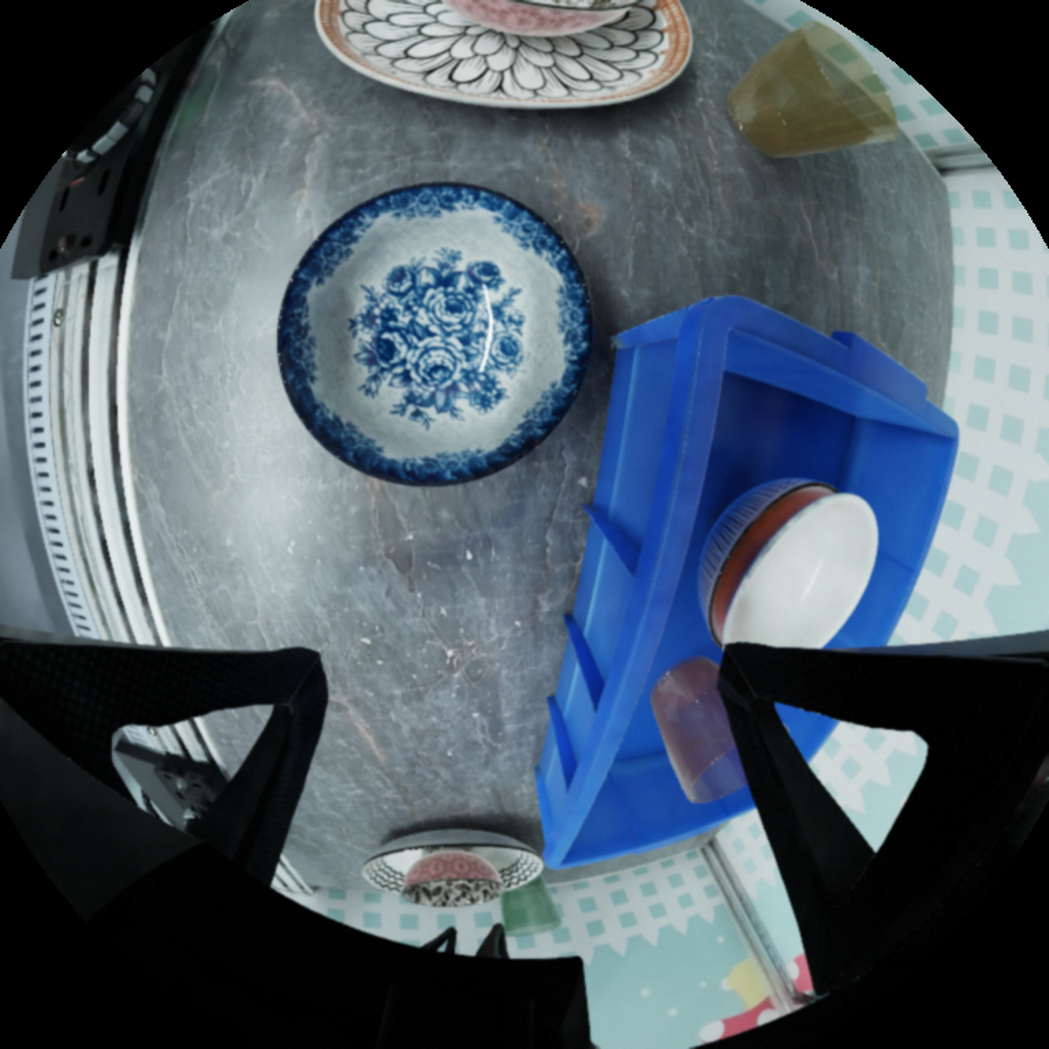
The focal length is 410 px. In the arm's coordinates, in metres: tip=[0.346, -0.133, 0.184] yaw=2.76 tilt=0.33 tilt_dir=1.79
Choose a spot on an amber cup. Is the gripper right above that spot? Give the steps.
Amber cup: pixel (769, 138)
Spot straight below the gripper: (471, 490)
Gap right in the image ≈ 0.179 m
Gap up in the image ≈ 0.233 m
Image right, in the arm's axes = (cos(yaw), sin(yaw)) = (cos(2.76), sin(2.76)) = (-0.928, 0.372)
Image up, in the arm's axes = (-sin(yaw), cos(yaw)) = (-0.372, -0.928)
Move = gap right × image right + gap up × image up = 0.179 × (-0.928, 0.372) + 0.233 × (-0.372, -0.928) = (-0.253, -0.150) m
New position = tip + move = (0.346, -0.133) + (-0.253, -0.150) = (0.093, -0.283) m
Length of the move = √((-0.253)² + (-0.150)²) = 0.294 m
Lined up (within 0.02 m)? 0.294 ≥ 0.02, so no
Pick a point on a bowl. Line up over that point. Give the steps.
Bowl: pixel (828, 549)
Spot straight below the gripper: (471, 490)
Gap right in the image ≈ 0.213 m
Gap up in the image ≈ -0.029 m
Image right, in the arm's axes = (cos(yaw), sin(yaw)) = (cos(2.76), sin(2.76)) = (-0.928, 0.372)
Image up, in the arm's axes = (-sin(yaw), cos(yaw)) = (-0.372, -0.928)
Move = gap right × image right + gap up × image up = 0.213 × (-0.928, 0.372) + (-0.029) × (-0.372, -0.928) = (-0.187, 0.106) m
New position = tip + move = (0.346, -0.133) + (-0.187, 0.106) = (0.159, -0.027) m
Length of the move = √((-0.187)² + 0.106²) = 0.215 m
Lined up before the move (within 0.02 m)? 0.215 ≥ 0.02, so no
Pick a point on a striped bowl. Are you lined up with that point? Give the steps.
Striped bowl: pixel (712, 551)
Spot straight below the gripper: (471, 490)
Gap right in the image ≈ 0.117 m
Gap up in the image ≈ -0.022 m
Image right, in the arm's axes = (cos(yaw), sin(yaw)) = (cos(2.76), sin(2.76)) = (-0.928, 0.372)
Image up, in the arm's axes = (-sin(yaw), cos(yaw)) = (-0.372, -0.928)
Move = gap right × image right + gap up × image up = 0.117 × (-0.928, 0.372) + (-0.022) × (-0.372, -0.928) = (-0.100, 0.064) m
New position = tip + move = (0.346, -0.133) + (-0.100, 0.064) = (0.246, -0.069) m
Length of the move = √((-0.100)² + 0.064²) = 0.119 m
Lined up (within 0.02 m)? 0.119 ≥ 0.02, so no
